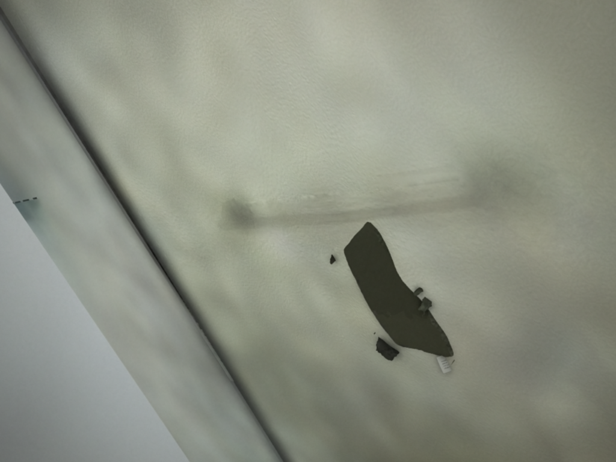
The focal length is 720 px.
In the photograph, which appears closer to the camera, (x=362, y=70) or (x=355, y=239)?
(x=362, y=70)

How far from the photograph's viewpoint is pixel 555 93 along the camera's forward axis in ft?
2.73

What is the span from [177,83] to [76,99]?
0.40 m

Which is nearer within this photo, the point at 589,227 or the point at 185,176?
the point at 589,227

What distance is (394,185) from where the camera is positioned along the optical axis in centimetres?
109.2

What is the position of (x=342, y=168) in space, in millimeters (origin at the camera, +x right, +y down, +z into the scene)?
(55, -100, 1148)

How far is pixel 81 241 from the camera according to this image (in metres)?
2.08

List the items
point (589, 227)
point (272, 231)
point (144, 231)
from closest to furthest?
point (589, 227) → point (272, 231) → point (144, 231)

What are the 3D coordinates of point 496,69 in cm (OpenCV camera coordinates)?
(22.6, -19.4, 86.3)

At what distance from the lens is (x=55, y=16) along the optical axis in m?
1.46

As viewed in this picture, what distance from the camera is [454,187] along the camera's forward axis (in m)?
1.02

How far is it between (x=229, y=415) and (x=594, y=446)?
3.934ft

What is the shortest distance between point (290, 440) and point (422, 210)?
3.392 feet

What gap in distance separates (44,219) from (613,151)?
5.803ft

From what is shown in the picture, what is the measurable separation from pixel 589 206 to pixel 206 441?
5.870 ft

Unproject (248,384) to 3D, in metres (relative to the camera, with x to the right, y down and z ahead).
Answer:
(-0.156, 0.400, 1.881)

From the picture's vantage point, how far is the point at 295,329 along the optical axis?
154.8cm

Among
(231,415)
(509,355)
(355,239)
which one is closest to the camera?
(509,355)

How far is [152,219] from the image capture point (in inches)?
66.73

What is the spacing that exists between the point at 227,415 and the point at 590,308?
1362mm

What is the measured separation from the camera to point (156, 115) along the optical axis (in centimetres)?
142.3

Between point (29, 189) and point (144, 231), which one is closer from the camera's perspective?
point (144, 231)

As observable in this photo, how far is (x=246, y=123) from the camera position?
124.5 cm
